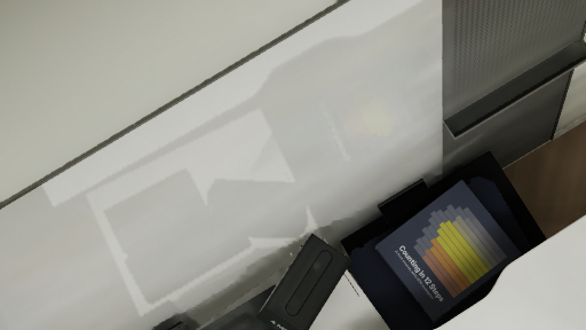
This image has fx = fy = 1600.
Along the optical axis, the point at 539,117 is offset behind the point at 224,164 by 1.1 metres.
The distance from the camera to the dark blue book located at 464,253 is 3.4 metres.
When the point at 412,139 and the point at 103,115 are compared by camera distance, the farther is the point at 412,139.
